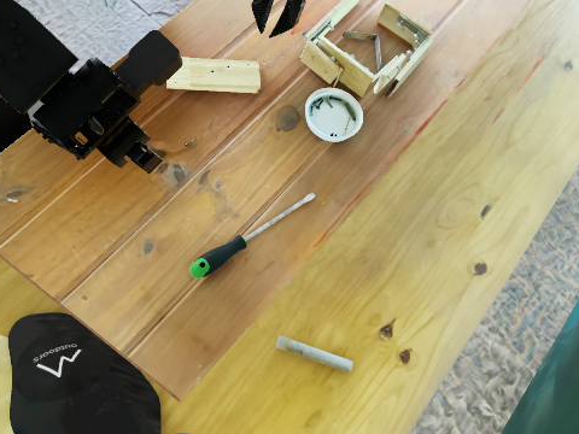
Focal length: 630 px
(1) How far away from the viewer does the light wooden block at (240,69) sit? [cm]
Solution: The camera is 108.1 centimetres from the light wooden block at (240,69).
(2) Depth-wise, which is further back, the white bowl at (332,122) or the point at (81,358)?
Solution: The white bowl at (332,122) is the more distant one.
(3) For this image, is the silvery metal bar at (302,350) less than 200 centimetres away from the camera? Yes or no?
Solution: Yes
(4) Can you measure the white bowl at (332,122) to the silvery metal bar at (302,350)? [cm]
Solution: Around 39.5 centimetres.
